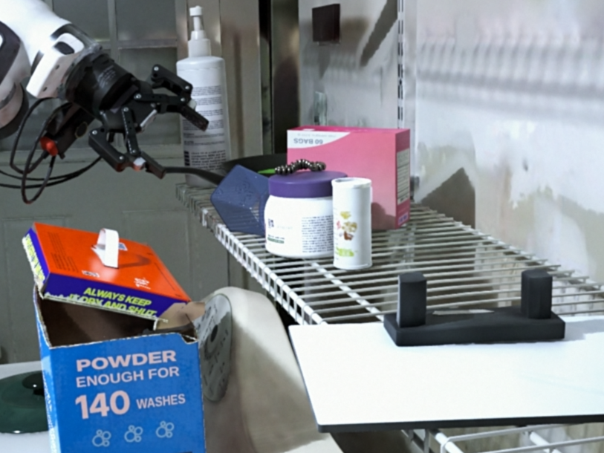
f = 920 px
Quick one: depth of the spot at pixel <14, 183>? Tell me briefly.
Estimated at 2648 mm.
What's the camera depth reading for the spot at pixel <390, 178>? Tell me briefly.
I'd estimate 1138 mm.
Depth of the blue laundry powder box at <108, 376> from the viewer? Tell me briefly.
Maybe 970 mm.
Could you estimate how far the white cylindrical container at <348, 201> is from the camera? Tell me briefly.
955 mm.
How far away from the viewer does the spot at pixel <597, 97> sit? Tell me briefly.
About 952 mm.
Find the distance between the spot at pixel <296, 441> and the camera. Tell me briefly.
The camera is 1120 mm from the spot at pixel <296, 441>.
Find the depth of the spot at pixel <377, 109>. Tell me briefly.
Approximately 1540 mm.
